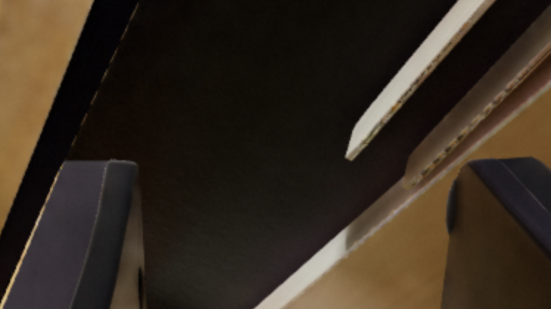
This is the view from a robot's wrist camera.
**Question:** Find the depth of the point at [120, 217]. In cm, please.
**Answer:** ~6.1 cm.

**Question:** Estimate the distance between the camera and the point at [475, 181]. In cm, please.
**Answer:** ~7.2 cm.

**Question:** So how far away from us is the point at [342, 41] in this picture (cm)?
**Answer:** ~25.6 cm.

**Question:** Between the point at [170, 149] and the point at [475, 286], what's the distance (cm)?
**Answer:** ~25.5 cm.

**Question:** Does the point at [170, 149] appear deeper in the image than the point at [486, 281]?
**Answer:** Yep.

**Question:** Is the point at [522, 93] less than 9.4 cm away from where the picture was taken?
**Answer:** Nope.

